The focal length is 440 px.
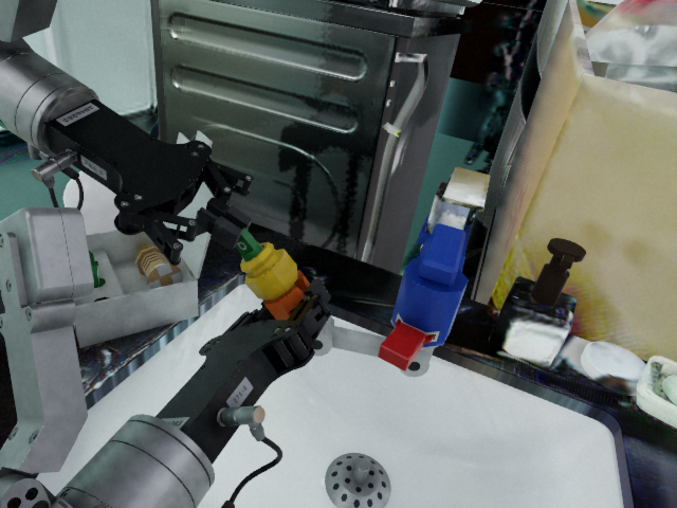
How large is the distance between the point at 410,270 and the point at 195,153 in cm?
18.2

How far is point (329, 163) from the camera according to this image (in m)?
0.83

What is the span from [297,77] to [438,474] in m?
0.66

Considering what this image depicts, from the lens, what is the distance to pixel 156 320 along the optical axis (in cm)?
43.8

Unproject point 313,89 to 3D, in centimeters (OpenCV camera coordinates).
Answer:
(-4.4, -29.0, 78.0)

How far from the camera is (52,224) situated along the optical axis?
0.19 m

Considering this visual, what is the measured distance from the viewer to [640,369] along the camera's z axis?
47.1 centimetres

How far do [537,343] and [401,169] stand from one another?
25.78 inches

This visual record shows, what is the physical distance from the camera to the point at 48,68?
0.997 ft

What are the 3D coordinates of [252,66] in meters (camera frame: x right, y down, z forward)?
(-0.157, -0.343, 0.808)

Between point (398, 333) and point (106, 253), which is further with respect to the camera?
point (106, 253)

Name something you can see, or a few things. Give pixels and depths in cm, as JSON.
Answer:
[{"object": "green wedge", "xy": [250, 247], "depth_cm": 32.0}, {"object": "pump bottle", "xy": [542, 330], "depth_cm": 45.4}, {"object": "grey disc", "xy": [352, 489], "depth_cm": 48.0}, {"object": "clip", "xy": [403, 337], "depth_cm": 31.6}, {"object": "white disc", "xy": [601, 358], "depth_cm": 47.8}, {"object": "tap", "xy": [456, 206], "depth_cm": 45.9}]

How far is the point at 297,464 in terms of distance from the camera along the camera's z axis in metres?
0.51

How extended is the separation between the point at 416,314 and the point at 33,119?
29.2 centimetres

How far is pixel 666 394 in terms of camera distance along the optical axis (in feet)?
1.46

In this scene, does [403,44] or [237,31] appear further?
[237,31]

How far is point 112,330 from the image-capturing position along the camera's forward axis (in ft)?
1.37

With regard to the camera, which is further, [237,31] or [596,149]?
[237,31]
